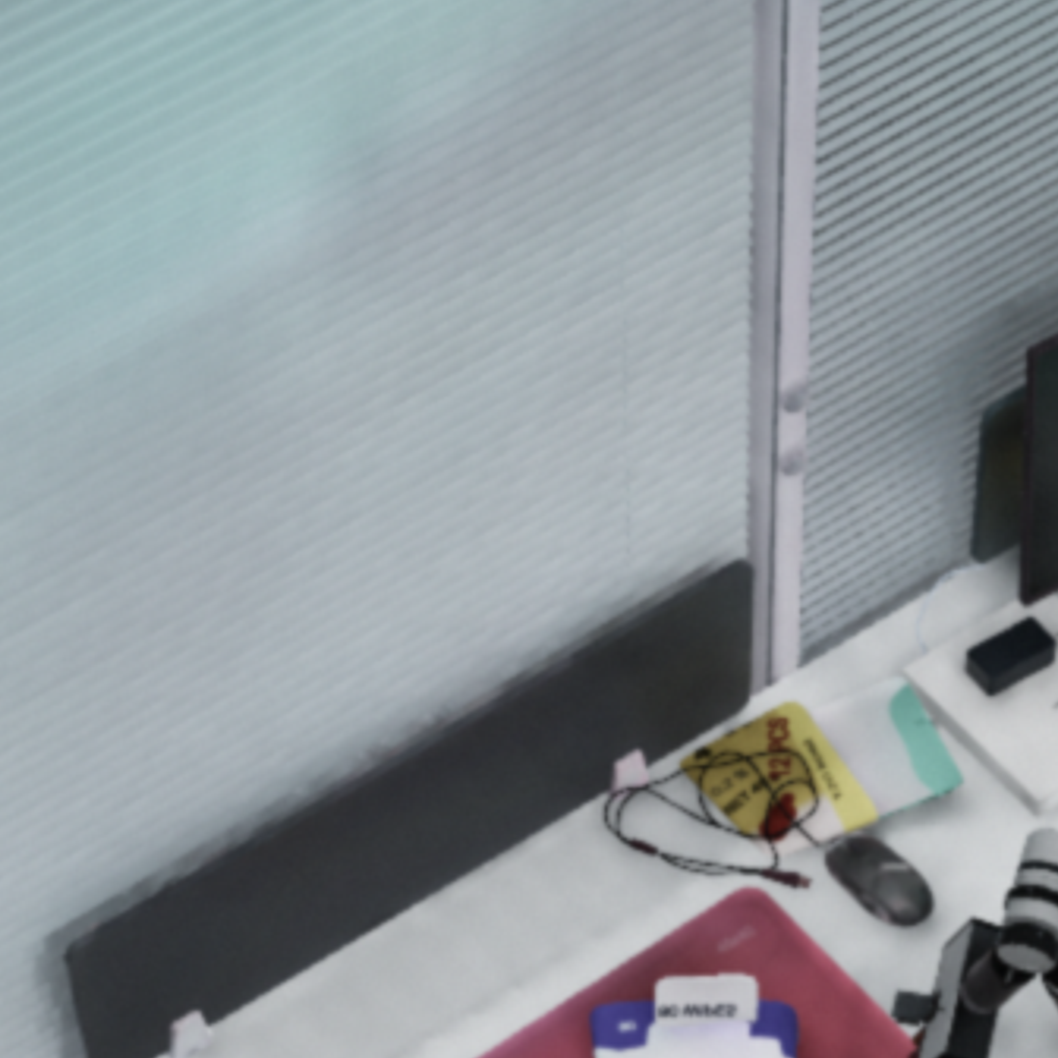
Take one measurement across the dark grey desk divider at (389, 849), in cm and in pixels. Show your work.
Physical span ≈ 80.6 cm
Edges: (79, 1028), (752, 640)
Span in pixels = √((752 - 79)² + (1028 - 640)²) = 777 px
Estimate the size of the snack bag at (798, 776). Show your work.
Physical span ≈ 13.1 cm
Edges: (734, 823), (834, 751)
Span in pixels = √((834 - 734)² + (823 - 751)²) = 123 px
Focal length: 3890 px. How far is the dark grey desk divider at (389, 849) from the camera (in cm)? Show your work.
Depth = focal length · physical span / span in pixels = 3890 · 80.6 / 777 = 403.5 cm
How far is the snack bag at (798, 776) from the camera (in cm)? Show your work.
Depth = focal length · physical span / span in pixels = 3890 · 13.1 / 123 = 414.3 cm
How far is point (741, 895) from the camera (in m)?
3.96
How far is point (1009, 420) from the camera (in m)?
4.04
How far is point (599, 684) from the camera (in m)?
3.88
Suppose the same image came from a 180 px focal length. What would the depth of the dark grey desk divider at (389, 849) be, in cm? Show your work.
Depth = focal length · physical span / span in pixels = 180 · 80.6 / 777 = 18.7 cm
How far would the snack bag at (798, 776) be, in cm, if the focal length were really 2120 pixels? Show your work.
Depth = focal length · physical span / span in pixels = 2120 · 13.1 / 123 = 225.8 cm
